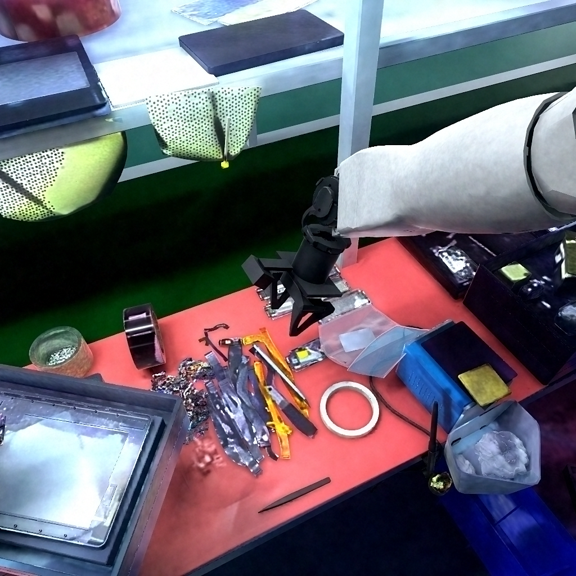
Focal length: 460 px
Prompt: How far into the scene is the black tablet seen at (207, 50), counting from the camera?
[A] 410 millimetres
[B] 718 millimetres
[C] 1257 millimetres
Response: B

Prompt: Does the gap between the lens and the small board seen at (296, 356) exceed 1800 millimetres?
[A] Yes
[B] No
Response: B

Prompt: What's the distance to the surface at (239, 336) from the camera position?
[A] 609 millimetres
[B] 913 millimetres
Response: B

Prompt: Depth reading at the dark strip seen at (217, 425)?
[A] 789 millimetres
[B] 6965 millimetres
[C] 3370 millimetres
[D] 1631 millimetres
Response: A

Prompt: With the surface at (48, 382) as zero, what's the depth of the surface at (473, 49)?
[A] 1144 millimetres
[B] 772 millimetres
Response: A

